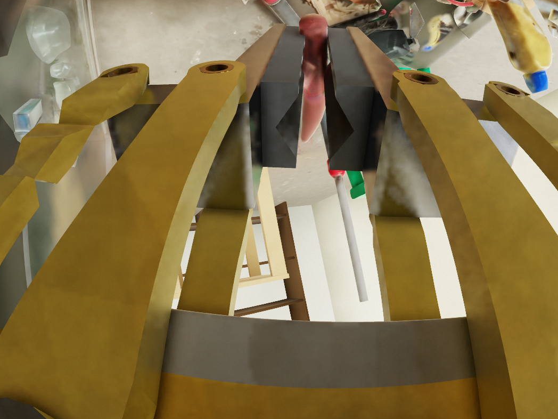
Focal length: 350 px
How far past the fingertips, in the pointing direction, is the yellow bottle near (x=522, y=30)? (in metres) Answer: 0.225 metres
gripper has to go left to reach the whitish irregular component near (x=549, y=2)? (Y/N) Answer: N
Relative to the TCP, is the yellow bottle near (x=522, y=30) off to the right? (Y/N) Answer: Y
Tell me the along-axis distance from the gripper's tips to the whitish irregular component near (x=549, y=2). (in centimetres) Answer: 20.0 centimetres
